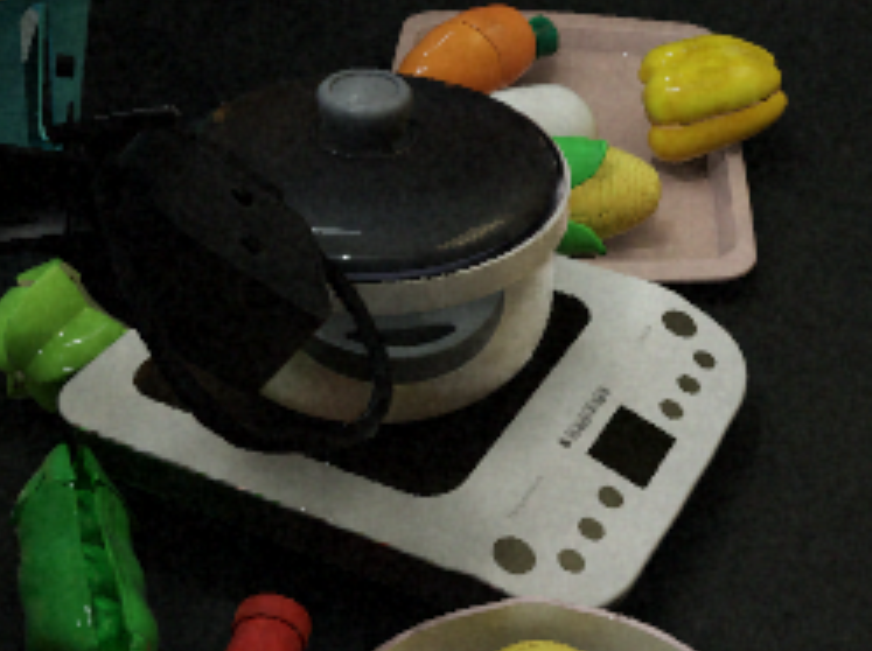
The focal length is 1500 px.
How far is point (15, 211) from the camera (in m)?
0.308
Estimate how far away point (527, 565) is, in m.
0.413
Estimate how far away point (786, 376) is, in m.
0.535
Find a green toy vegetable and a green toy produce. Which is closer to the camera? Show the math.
Green toy vegetable: at (134, 624), depth ≈ 39.5 cm
Green toy produce: at (33, 323), depth ≈ 47.4 cm
Comparison: 39.5 < 47.4
Closer to the camera: green toy vegetable
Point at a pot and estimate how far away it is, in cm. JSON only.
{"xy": [464, 330], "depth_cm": 40.3}
